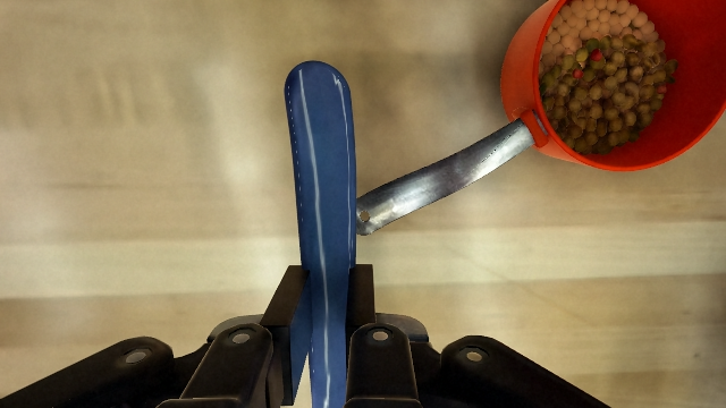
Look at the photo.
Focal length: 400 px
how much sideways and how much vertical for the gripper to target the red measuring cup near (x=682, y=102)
13.7cm to the right, 6.0cm up
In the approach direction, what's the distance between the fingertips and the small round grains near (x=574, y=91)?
~5.7cm
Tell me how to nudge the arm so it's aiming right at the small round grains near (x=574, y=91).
9.9cm to the right, 6.4cm up
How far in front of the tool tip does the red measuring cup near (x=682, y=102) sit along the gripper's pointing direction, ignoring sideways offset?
~4.7cm
